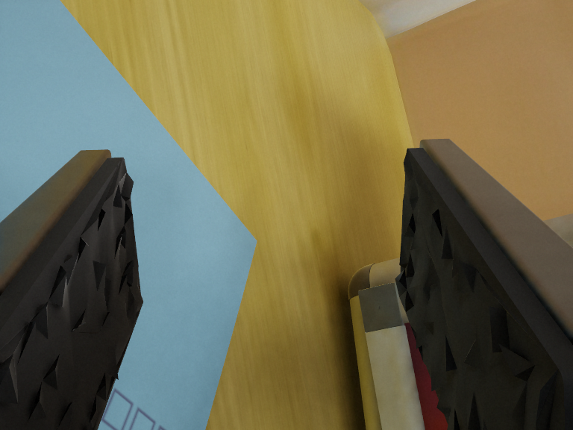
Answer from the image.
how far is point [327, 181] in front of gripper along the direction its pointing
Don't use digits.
Two hundred thirty-four millimetres.
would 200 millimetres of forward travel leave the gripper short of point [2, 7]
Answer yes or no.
No.
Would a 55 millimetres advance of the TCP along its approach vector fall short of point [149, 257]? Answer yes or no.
Yes.
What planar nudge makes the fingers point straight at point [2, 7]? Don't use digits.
Seventy-one millimetres left and twenty-one millimetres up.
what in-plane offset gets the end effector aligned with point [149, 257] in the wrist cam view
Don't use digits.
Thirty-seven millimetres left and fifty-one millimetres down.
